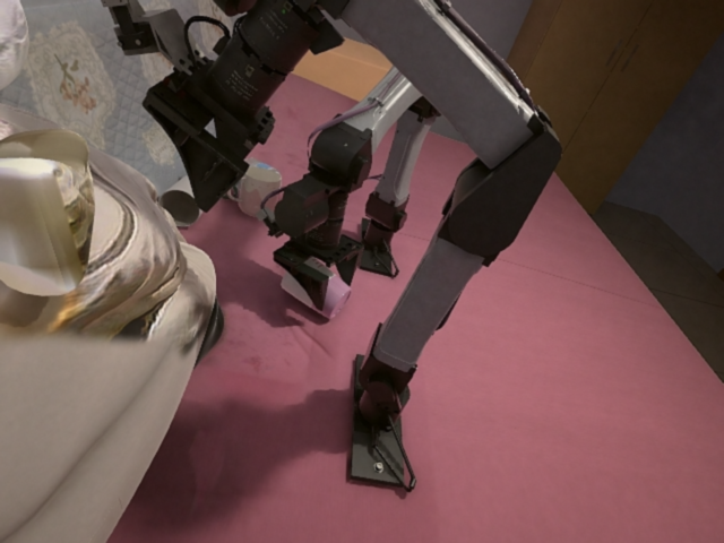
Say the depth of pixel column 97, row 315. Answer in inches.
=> 11.8 inches
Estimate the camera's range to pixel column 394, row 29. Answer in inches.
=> 13.3 inches
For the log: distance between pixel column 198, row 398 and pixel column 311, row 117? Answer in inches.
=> 46.9 inches
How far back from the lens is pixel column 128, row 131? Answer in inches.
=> 34.2 inches
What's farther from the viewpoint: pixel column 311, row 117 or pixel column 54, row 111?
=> pixel column 311, row 117
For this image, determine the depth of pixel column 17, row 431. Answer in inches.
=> 9.6 inches
